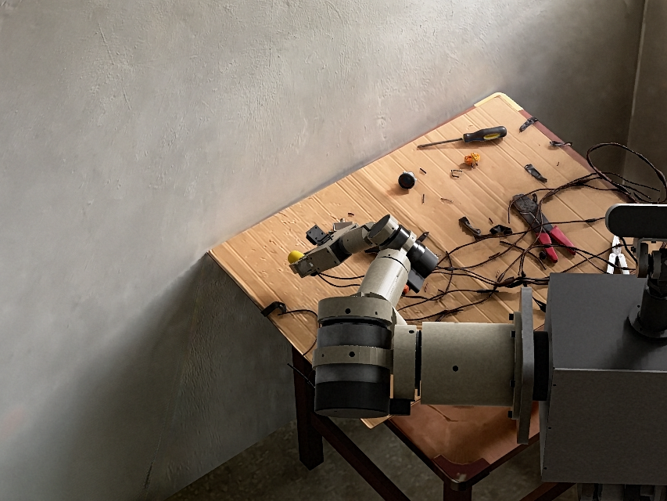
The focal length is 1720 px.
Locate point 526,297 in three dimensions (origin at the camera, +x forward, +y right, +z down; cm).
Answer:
(244.5, 27.4, 6.6)

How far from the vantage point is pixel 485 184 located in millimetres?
3452

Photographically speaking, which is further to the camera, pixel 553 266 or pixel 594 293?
pixel 553 266

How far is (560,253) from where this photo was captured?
3.322 metres

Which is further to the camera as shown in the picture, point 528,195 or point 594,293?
point 528,195

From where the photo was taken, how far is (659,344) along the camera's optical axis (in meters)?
2.358

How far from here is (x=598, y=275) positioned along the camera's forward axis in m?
2.446

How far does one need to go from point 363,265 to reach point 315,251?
0.236m

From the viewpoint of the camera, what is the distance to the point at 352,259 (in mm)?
3325

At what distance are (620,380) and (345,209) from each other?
1.163 metres

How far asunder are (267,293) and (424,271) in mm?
418

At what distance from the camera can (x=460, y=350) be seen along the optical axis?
2.423 metres

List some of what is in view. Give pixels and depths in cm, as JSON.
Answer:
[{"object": "brown wire", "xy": [658, 174], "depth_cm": 341.2}]

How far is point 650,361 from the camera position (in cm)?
233.9

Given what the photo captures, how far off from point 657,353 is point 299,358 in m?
1.306

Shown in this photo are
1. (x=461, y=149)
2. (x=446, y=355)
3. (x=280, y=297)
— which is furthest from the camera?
(x=461, y=149)

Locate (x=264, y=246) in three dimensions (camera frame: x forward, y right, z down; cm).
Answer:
(335.3, -13.4, -0.7)

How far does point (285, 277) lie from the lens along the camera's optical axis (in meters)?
3.298
